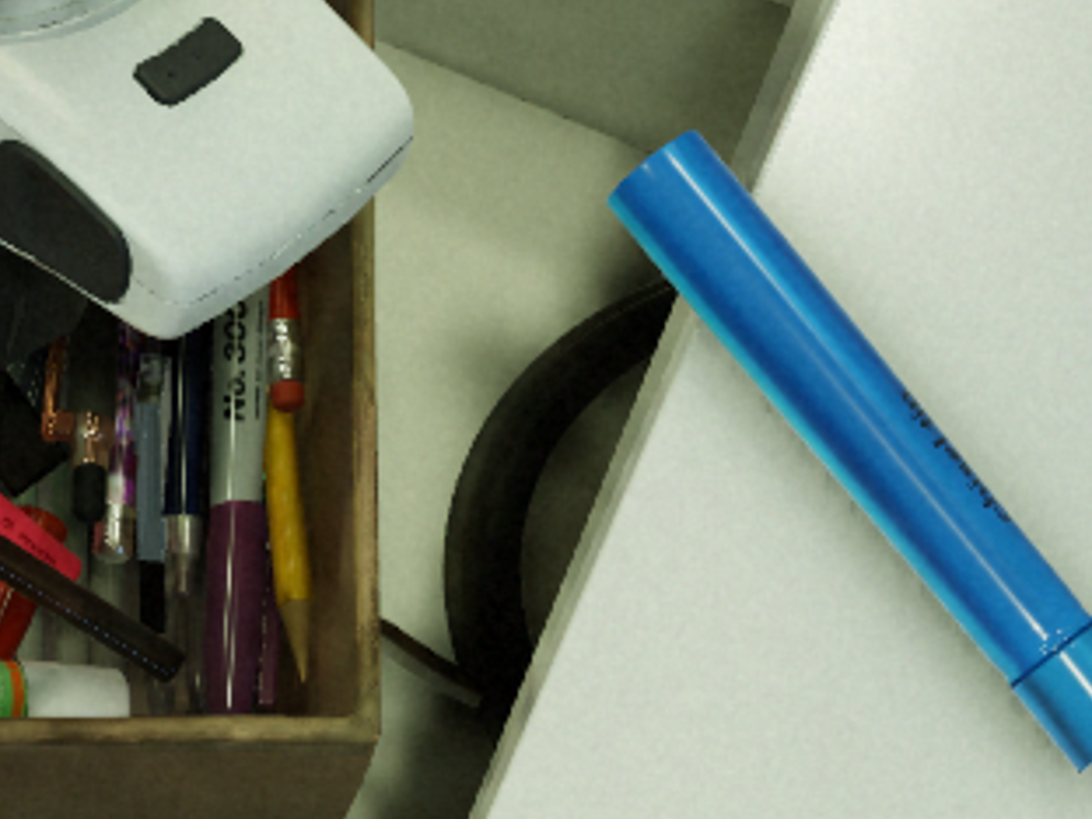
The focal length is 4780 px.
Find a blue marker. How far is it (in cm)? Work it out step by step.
Location: (831, 400)
Endpoints: (647, 161), (1053, 654)
Size in pixels = sqrt((1053 - 647)^2 + (654 - 161)^2) = 639 px
True size ≈ 10.0 cm
Distance = focal length * true size / size in pixels = 4780 * 10.0 / 639 = 74.8 cm
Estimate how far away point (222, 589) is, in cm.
100.5
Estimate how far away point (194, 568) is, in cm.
101.0
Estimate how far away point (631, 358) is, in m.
1.173
